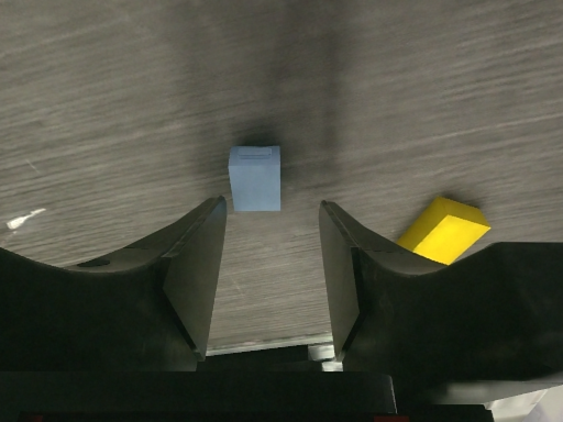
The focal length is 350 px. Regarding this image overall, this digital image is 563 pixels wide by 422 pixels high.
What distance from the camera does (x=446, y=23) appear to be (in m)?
0.114

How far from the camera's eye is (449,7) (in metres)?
0.110

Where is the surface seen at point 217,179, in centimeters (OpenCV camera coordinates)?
(-2.9, -1.4, 15.6)

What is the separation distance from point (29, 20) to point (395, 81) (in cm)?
12.4

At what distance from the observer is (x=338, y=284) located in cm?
11.0

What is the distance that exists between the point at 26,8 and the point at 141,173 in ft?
0.220

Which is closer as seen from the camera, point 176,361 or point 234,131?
point 176,361

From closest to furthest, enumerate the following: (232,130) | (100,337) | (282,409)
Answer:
(282,409)
(100,337)
(232,130)

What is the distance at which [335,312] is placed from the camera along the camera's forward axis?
116 millimetres

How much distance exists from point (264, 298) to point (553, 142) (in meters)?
0.170

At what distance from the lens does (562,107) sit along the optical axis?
0.442 ft

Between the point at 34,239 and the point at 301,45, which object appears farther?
the point at 34,239

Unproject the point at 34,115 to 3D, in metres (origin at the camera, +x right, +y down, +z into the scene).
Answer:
(-0.095, -0.037, 0.134)

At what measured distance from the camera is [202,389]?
27 mm

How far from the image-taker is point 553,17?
0.113 m

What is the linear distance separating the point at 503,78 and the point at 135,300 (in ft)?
0.462

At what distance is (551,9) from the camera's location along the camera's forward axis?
111 millimetres
